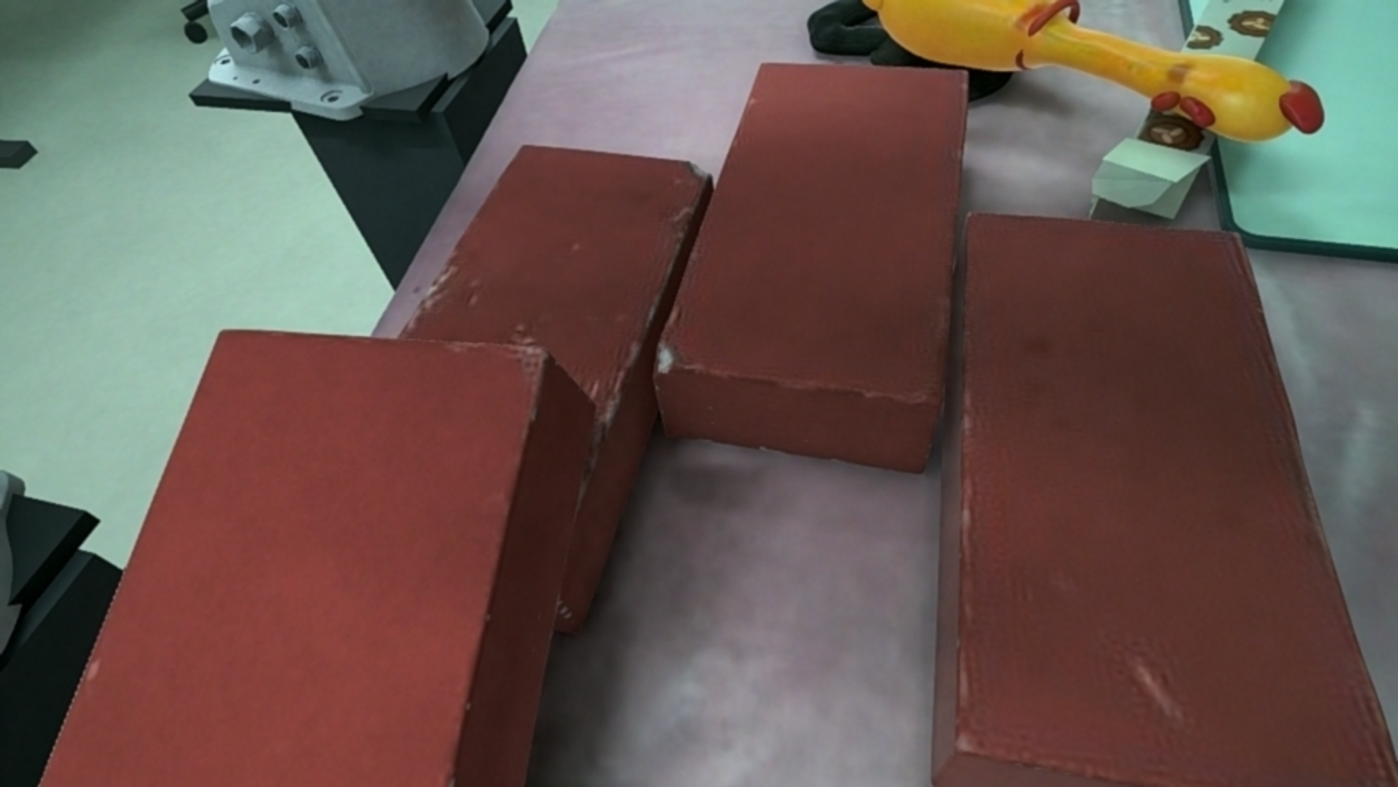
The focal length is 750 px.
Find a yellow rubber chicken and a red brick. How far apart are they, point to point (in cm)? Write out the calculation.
Yellow rubber chicken: pixel (1223, 101), depth ≈ 36.0 cm
Red brick: pixel (811, 198), depth ≈ 36.8 cm
Gap in the image plane ≈ 20.0 cm
Depth gap = 36.8 - 36.0 = 0.8 cm
Distance = √(gap in the image plane² + depth gap²) = √(20.0² + 0.8²) = 20.0 cm
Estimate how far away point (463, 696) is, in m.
0.197
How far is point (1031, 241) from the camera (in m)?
0.336
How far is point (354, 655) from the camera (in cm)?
20.6
